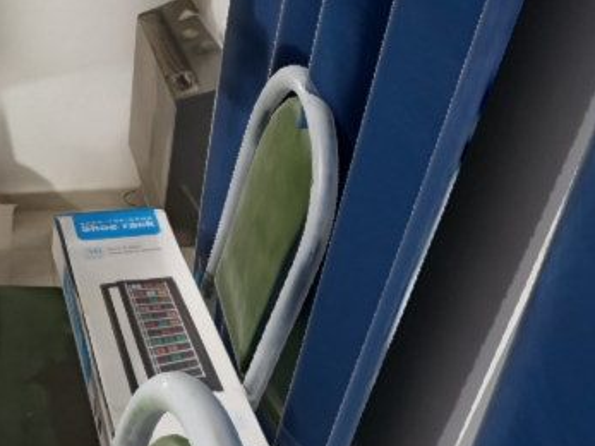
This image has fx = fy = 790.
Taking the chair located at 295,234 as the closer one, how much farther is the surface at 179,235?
66.1cm.

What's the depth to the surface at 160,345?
113.6cm.

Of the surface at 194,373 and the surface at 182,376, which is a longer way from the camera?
The surface at 194,373.

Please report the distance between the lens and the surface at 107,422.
100.4cm.

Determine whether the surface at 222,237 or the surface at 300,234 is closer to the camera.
The surface at 300,234.

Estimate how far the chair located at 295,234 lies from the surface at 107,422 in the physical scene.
34.7cm.

